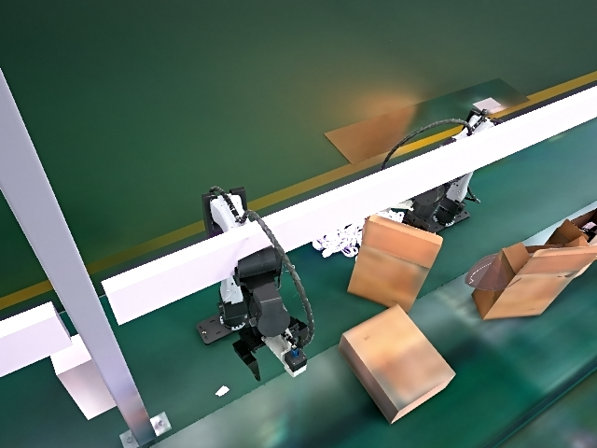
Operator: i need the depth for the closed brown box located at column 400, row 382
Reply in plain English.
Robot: It's about 118.5 cm away.
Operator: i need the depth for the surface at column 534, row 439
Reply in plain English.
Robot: It's about 120.7 cm away.
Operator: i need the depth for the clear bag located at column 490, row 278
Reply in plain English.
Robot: It's about 132.3 cm away.
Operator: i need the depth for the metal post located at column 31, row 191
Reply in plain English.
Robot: It's about 50.1 cm away.
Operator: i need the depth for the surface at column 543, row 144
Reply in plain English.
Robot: It's about 200.7 cm away.
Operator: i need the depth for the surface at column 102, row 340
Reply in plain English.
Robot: It's about 74.9 cm away.
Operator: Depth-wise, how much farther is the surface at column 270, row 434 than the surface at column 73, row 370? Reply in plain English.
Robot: Depth difference is 35.3 cm.
